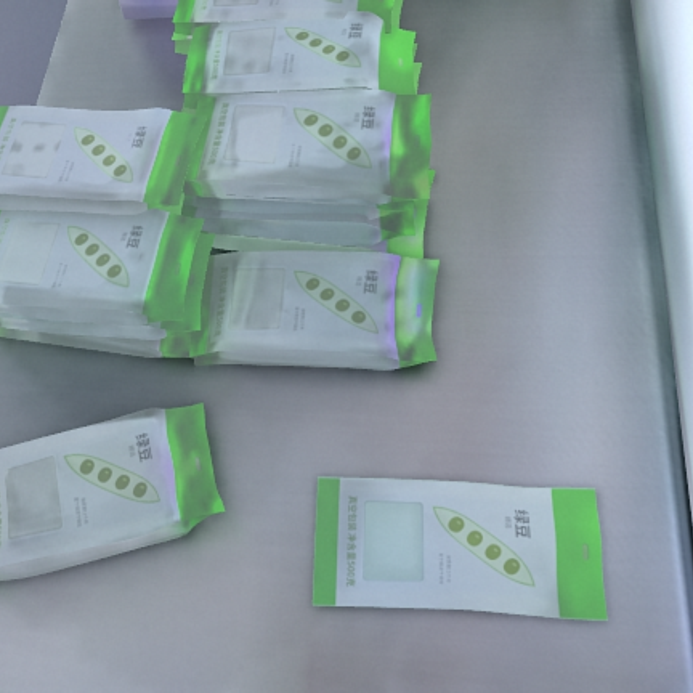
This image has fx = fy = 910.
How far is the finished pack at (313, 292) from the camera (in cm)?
108.9
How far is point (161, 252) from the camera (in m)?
1.010
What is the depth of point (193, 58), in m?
1.095
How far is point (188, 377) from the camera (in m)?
1.038
